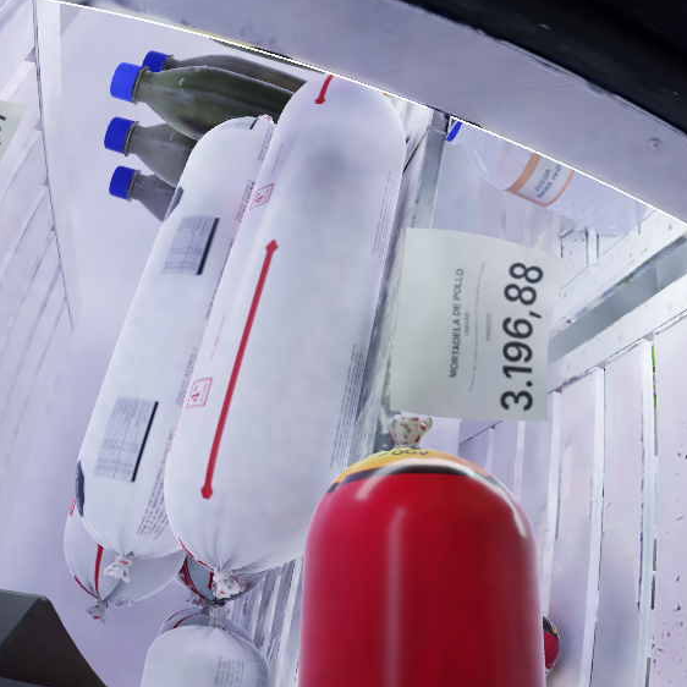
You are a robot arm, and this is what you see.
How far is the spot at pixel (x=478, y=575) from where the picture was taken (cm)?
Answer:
13.1 centimeters.
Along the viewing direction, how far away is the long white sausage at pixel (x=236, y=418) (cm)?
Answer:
24.7 centimeters from the camera.
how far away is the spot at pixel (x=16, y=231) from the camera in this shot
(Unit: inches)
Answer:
About 16.0 inches from the camera.
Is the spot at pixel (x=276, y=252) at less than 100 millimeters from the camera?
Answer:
no
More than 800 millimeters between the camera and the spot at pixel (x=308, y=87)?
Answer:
no
